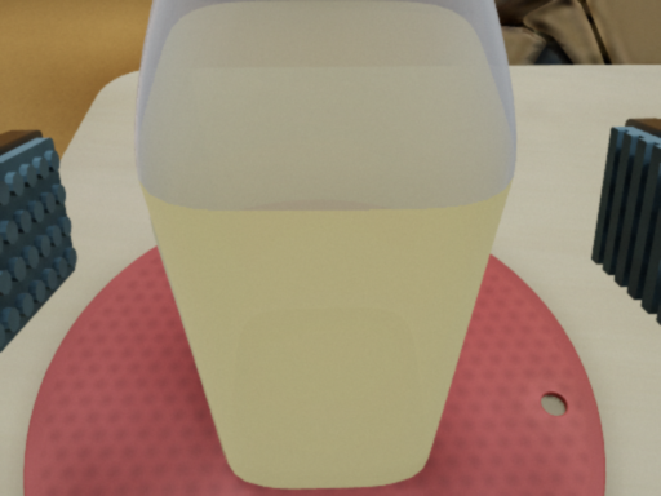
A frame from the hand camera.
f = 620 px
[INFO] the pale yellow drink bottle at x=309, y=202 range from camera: 8.8 cm
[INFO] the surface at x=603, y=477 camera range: 18.2 cm
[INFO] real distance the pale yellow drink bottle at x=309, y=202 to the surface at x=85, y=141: 22.8 cm
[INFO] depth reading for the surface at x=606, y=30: 68.3 cm
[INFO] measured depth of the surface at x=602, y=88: 31.4 cm
